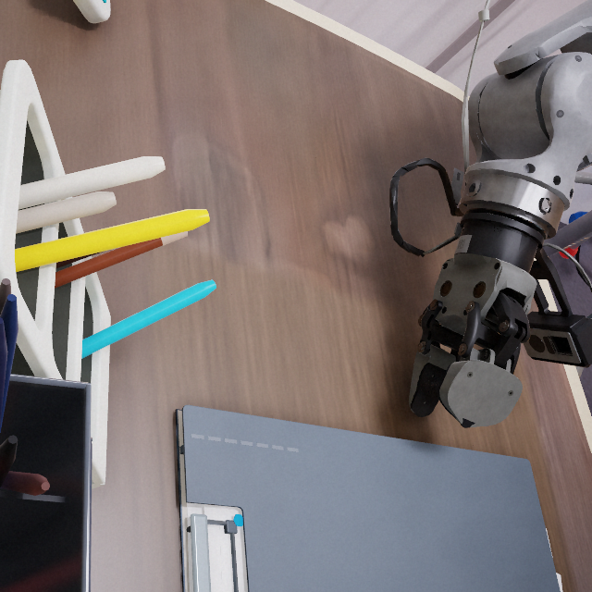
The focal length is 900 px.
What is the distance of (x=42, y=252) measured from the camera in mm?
363

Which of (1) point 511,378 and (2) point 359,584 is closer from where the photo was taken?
(2) point 359,584

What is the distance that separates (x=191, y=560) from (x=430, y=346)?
255 millimetres

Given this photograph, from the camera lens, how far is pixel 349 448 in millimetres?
625

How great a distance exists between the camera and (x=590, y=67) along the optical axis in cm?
65.0

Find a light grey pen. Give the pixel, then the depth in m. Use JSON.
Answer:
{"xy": [53, 214], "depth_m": 0.374}

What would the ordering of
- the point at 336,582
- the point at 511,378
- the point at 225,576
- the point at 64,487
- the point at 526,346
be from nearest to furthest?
the point at 64,487, the point at 225,576, the point at 336,582, the point at 511,378, the point at 526,346

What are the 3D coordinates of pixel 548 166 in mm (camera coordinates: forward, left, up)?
(650, -181, 93)

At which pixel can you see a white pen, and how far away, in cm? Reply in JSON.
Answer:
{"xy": [57, 186], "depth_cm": 38.0}

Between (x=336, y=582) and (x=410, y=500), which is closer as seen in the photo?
(x=336, y=582)

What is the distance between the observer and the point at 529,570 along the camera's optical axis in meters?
0.677

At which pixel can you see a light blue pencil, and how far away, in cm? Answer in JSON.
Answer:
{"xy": [184, 296], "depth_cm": 50.5}

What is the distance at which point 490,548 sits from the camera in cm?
66.3

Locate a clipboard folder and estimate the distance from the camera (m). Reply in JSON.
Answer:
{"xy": [351, 538], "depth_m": 0.590}

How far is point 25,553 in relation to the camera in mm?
370

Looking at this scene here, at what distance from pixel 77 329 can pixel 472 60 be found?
0.389 meters

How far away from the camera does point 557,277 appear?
0.708 m

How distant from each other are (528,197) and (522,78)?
0.308ft

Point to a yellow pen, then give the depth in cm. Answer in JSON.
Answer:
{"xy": [57, 253], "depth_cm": 36.5}

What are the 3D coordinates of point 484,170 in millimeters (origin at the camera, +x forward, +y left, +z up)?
(665, -139, 92)

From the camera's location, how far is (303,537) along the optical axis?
568mm

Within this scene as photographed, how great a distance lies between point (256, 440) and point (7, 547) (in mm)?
217
